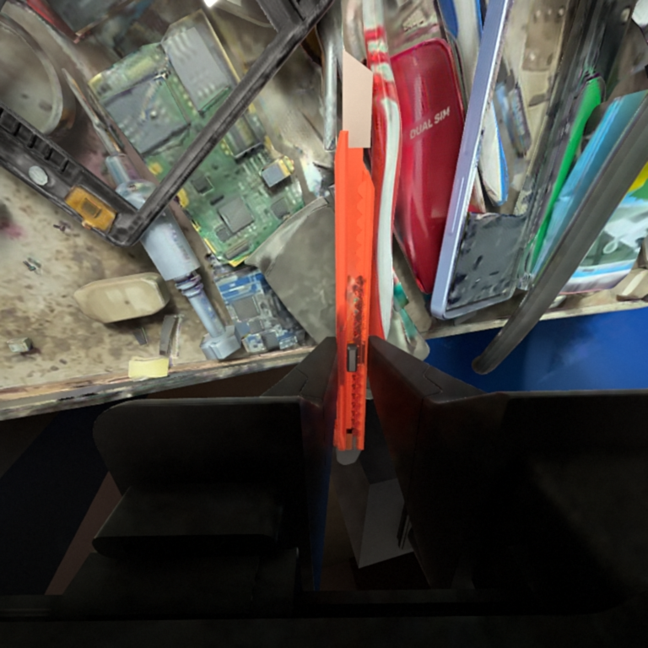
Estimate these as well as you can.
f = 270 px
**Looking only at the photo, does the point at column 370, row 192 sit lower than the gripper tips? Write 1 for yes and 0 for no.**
0.

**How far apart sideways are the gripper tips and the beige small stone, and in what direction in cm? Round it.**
Left: 9 centimetres.

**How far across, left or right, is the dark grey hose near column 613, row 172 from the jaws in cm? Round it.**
Right: 11 centimetres.

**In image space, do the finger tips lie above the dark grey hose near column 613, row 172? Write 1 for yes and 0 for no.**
0.

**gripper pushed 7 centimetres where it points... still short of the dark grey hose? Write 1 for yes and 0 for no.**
0

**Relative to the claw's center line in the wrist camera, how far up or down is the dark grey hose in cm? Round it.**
Up: 7 centimetres.

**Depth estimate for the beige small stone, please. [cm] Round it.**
12 centimetres.

